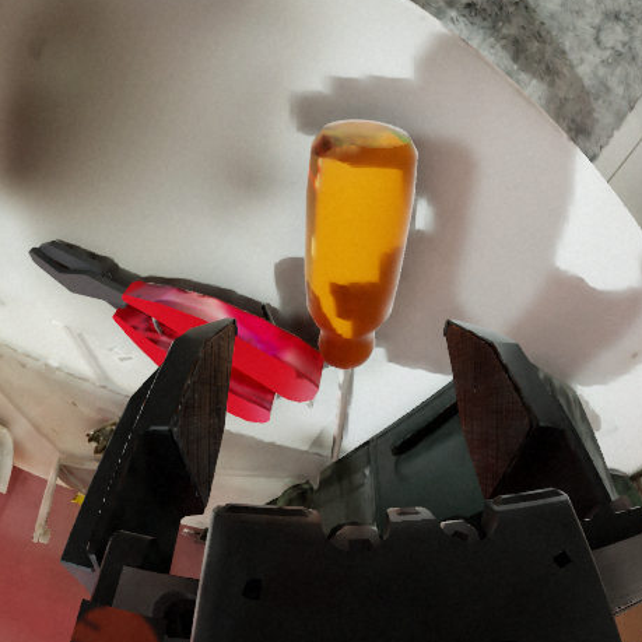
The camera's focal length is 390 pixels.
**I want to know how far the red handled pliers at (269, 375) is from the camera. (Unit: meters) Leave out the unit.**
0.143

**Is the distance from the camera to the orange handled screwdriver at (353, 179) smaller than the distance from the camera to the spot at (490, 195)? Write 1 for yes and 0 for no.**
1

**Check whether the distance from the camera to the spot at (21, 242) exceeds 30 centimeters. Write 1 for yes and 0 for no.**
0

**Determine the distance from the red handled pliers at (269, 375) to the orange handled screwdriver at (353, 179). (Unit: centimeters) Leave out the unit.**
8.4

